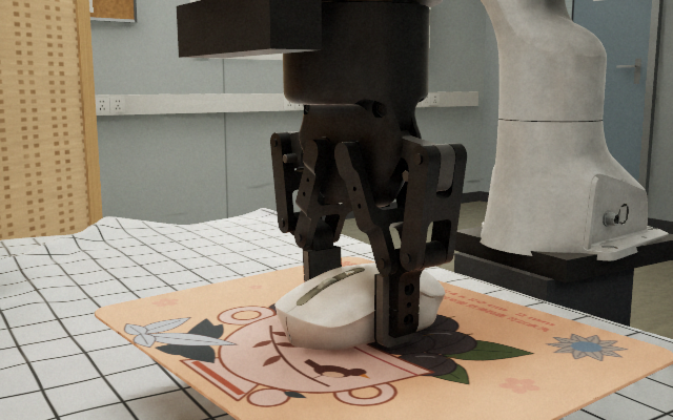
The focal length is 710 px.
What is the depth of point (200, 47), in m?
0.334
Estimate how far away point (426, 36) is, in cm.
34.7
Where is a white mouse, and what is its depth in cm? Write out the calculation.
Position in the image: (346, 311)
Edges: (279, 320), (374, 301)
Size in the image = sqrt((374 - 279)^2 + (320 - 301)^2) = 97 px
Physical size: about 5.0 cm
Depth = focal length * physical size / size in the image = 710 * 5.0 / 97 = 36.6 cm
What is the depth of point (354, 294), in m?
0.362
